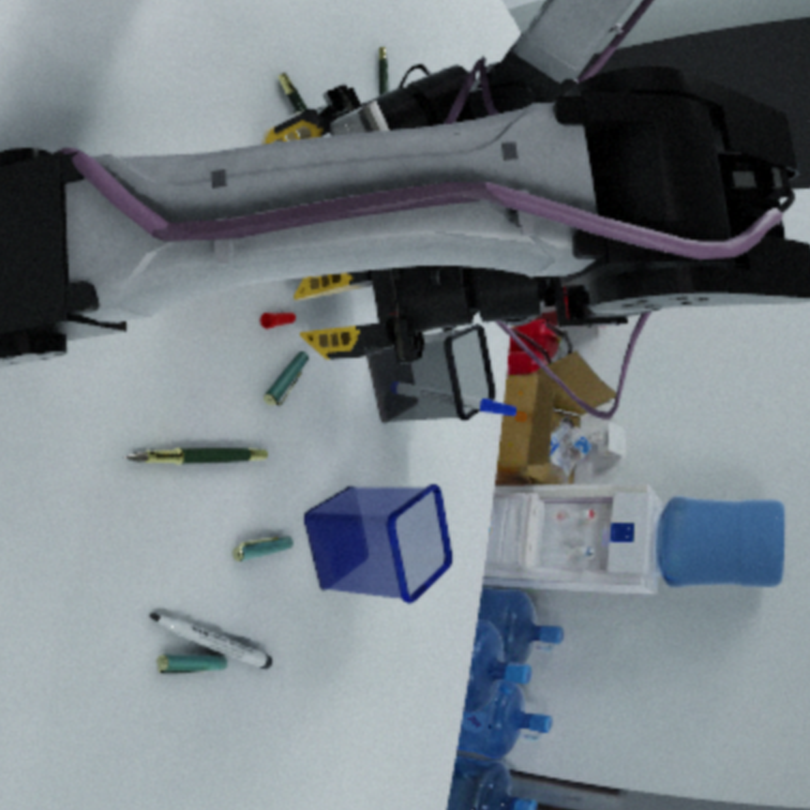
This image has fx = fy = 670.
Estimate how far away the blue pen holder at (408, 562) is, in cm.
61.2
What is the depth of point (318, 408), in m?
0.608
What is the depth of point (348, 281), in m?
0.509
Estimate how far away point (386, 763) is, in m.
0.686
